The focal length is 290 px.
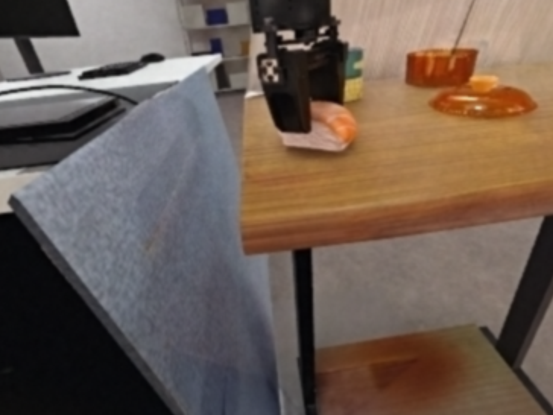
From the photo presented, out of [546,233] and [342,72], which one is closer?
[342,72]

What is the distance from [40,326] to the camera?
0.427m

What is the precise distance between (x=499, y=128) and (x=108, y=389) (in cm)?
53.8

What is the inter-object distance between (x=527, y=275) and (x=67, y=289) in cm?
86.3

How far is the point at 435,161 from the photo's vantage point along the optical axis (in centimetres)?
17.9

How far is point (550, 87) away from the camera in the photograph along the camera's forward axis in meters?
0.303

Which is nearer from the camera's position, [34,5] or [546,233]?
[546,233]

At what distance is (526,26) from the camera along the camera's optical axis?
0.409 meters

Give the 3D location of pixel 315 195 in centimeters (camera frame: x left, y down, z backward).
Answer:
(-2.2, -0.8, -15.9)

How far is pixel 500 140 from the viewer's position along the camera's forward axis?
19.6cm

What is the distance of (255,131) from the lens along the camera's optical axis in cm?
27.0

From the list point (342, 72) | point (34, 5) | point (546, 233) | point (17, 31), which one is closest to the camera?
point (342, 72)

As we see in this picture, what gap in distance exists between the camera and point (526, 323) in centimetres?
63.0

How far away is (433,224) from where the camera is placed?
5.63 inches

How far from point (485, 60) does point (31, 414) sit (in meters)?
0.839

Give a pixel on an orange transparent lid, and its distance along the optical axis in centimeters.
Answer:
(508,99), 23.0 centimeters

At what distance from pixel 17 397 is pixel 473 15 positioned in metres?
0.817

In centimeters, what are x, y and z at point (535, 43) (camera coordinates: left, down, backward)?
(-41.3, -26.3, -42.3)
